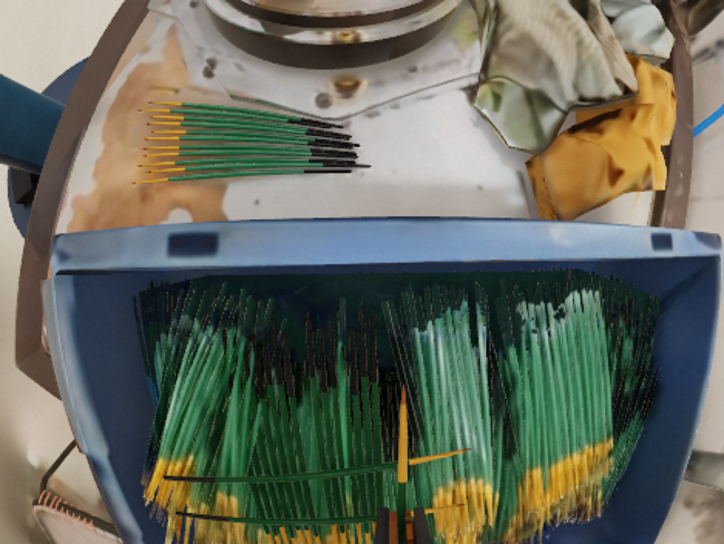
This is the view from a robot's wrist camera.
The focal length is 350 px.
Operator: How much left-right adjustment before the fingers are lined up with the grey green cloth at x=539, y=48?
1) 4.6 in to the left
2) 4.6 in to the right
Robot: 2
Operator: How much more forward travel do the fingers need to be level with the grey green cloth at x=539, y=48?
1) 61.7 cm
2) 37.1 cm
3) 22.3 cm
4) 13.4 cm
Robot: 4
